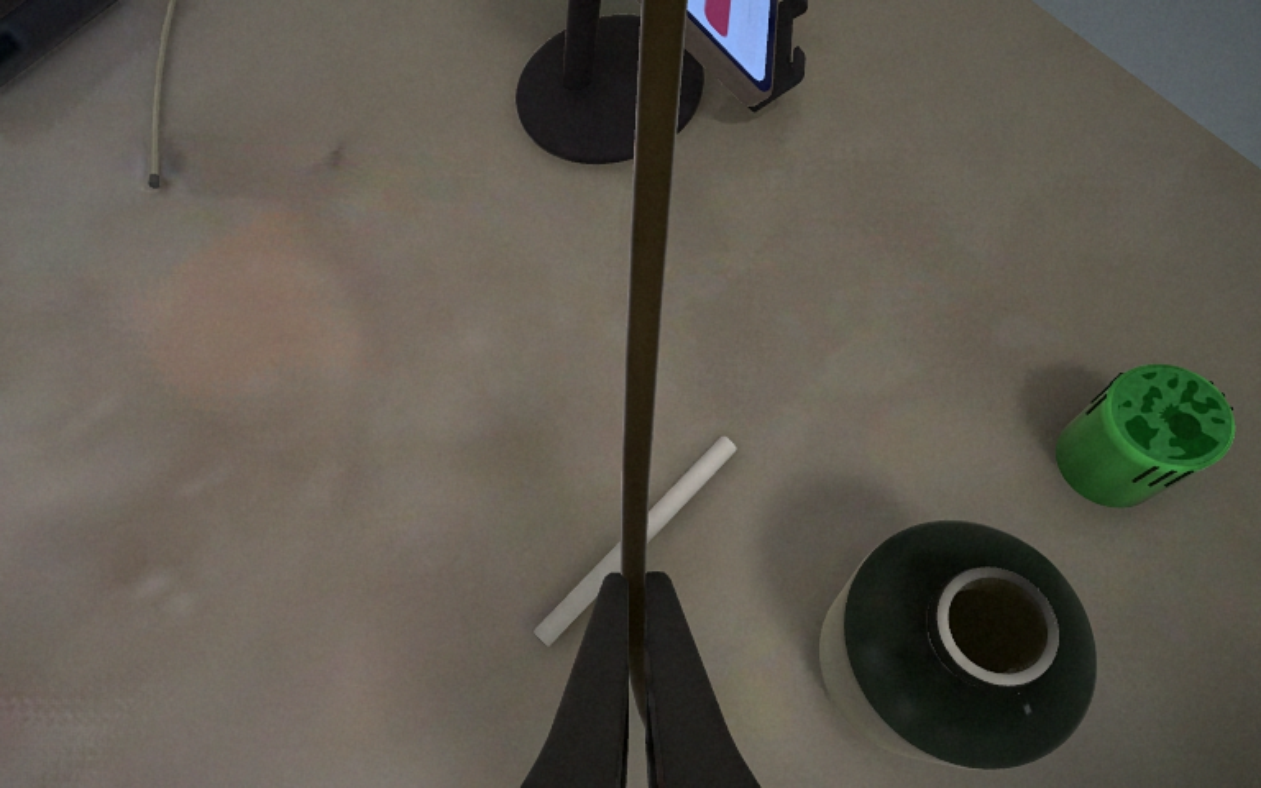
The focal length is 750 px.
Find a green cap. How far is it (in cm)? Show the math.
Position in the image: (1104, 463)
Opposite edges: (1112, 379), (1172, 486)
Size in pixels = sqrt((1172 - 1112)^2 + (486 - 379)^2) = 123 px
Physical size: about 3.9 cm
Depth = focal length * physical size / size in pixels = 750 * 3.9 / 123 = 23.8 cm
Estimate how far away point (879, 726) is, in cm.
19.4
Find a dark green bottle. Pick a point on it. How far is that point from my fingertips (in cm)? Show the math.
Where the fingertips would meet: at (636, 594), depth: about 11.4 cm
Dark green bottle: at (940, 614), depth: about 16.7 cm
Forward = object depth - fingertip depth = 16.7 - 11.4 = 5.3 cm
Right of the fingertips: about 6.8 cm
Down from the fingertips: about 1.9 cm
Distance = sqrt(forward^2 + right^2 + down^2) = sqrt(5.3^2 + 6.8^2 + 1.9^2) = 8.8 cm
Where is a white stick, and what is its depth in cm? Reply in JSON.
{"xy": [669, 501], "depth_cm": 28.6}
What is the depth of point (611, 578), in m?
0.107
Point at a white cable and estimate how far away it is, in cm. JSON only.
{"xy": [155, 114], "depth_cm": 42.4}
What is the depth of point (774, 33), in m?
0.346
